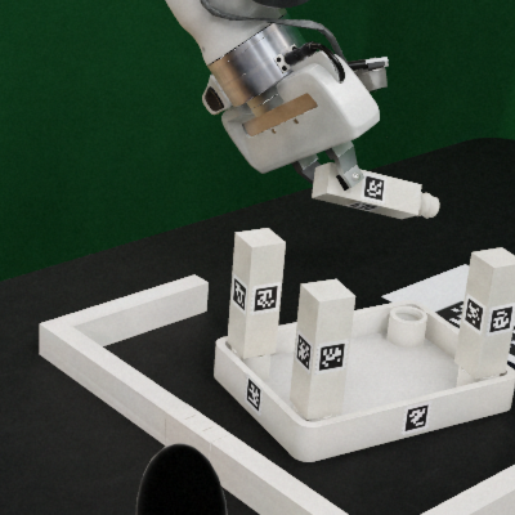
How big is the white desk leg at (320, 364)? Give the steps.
Real span ≈ 10.6 cm
Edge pixels: (315, 418), (329, 279)
Span in the image = √((329 − 315)² + (418 − 279)²) = 140 px
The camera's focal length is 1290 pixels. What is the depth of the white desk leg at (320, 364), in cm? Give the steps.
Depth = focal length × real span ÷ span in the image = 1290 × 10.6 ÷ 140 = 97.7 cm
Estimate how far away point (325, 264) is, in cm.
129.3
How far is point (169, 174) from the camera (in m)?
2.264
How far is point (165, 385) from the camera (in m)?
1.060
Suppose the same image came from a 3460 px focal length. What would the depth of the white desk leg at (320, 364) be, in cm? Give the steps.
Depth = focal length × real span ÷ span in the image = 3460 × 10.6 ÷ 140 = 262.0 cm
